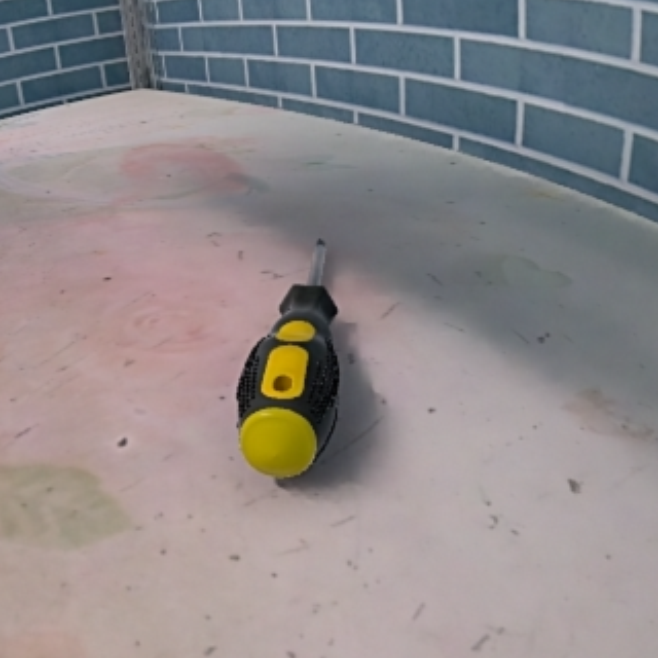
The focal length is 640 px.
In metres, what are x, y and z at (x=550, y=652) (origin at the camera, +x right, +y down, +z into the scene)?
(0.048, 0.062, 0.114)

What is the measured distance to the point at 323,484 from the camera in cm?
15.5

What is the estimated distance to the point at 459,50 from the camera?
0.48m

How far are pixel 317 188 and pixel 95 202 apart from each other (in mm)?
131

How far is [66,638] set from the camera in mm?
109

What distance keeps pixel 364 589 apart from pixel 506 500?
0.05 metres

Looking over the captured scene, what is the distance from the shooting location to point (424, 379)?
19.8 cm

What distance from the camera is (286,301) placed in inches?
8.34

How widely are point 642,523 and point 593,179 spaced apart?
33.8cm

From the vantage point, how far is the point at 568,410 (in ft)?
0.61

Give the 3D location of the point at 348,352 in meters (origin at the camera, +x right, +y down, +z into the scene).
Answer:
(0.006, 0.008, 0.210)

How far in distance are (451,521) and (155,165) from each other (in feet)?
1.18

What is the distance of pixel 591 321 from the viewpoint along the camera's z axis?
0.24 metres

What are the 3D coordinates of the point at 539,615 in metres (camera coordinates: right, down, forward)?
(0.047, 0.057, 0.122)

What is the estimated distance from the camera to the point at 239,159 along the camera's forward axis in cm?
43.6

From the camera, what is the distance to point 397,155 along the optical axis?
17.70 inches
